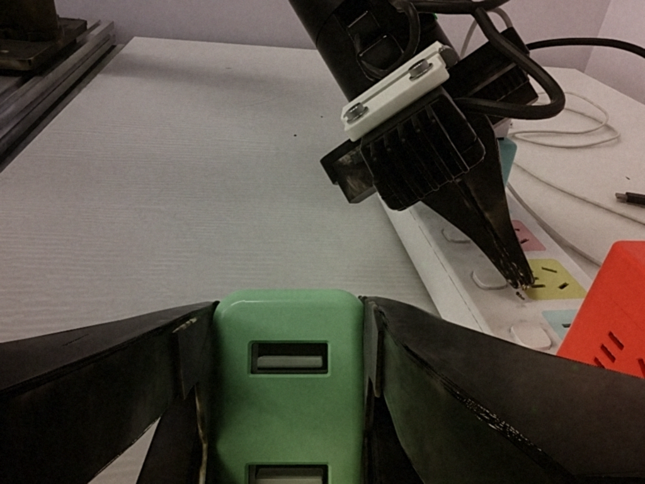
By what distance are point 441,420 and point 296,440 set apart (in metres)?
0.05

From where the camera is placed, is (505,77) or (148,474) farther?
(505,77)

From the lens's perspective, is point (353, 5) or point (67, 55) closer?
point (353, 5)

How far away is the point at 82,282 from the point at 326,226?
0.503 ft

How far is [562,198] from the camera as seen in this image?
0.41 m

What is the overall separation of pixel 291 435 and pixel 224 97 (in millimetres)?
515

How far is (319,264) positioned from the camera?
30.4 centimetres

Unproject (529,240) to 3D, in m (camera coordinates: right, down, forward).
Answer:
(0.121, -0.001, 0.294)

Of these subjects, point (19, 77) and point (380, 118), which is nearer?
point (380, 118)

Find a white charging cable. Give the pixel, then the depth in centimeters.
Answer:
(562, 146), 50.9 centimeters

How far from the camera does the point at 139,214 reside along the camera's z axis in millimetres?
332

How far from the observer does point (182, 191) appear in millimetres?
363

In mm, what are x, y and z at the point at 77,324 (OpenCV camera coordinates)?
(-119, 40, 244)

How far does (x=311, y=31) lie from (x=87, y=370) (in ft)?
0.81

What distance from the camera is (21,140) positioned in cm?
45.6

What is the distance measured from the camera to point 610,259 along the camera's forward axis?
0.18 meters

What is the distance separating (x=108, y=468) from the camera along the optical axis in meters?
0.18

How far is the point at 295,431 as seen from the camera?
0.08m
